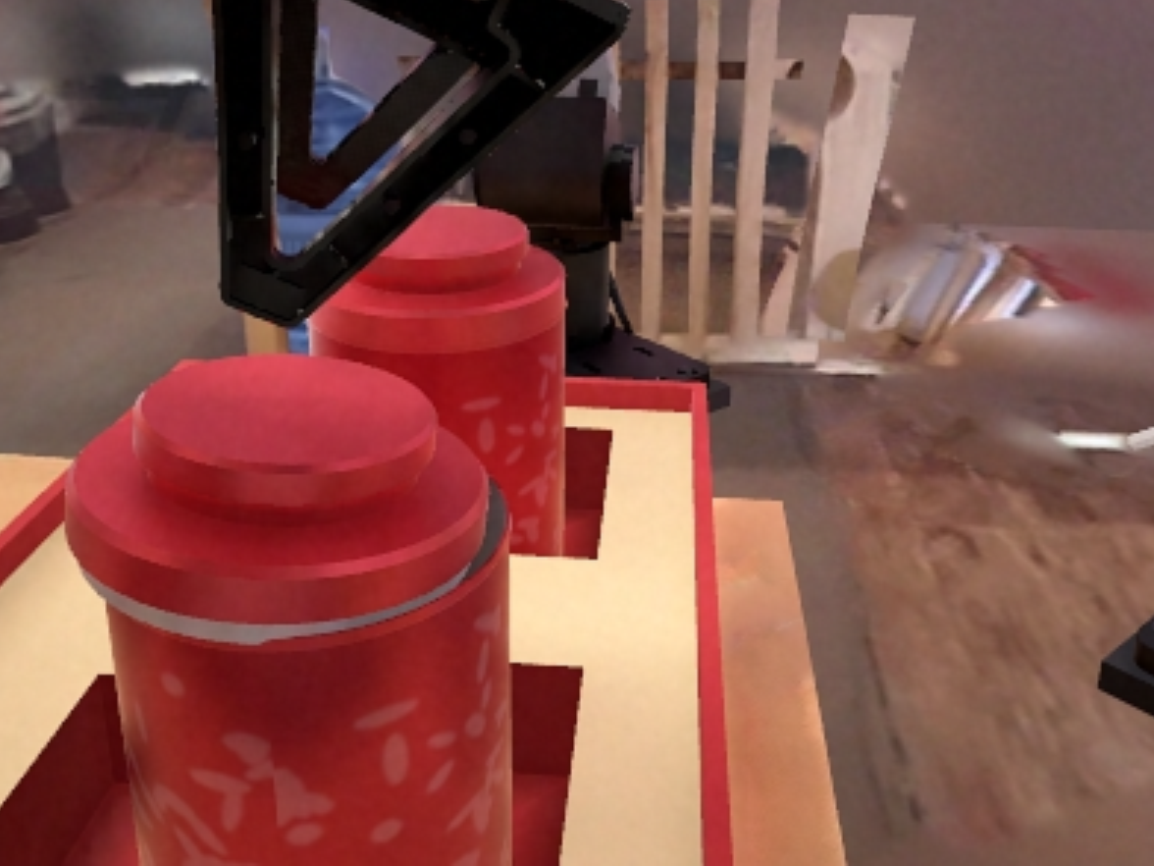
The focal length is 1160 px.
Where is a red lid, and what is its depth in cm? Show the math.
Location: (231, 490)
Edge pixels: (64, 499), (487, 499)
Size in pixels = 487 - 64 = 423 px
True size ≈ 9.1 cm
Distance = focal length * true size / size in pixels = 1160 * 9.1 / 423 = 25.0 cm
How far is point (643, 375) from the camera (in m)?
0.634
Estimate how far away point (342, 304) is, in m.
0.389
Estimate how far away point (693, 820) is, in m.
0.283
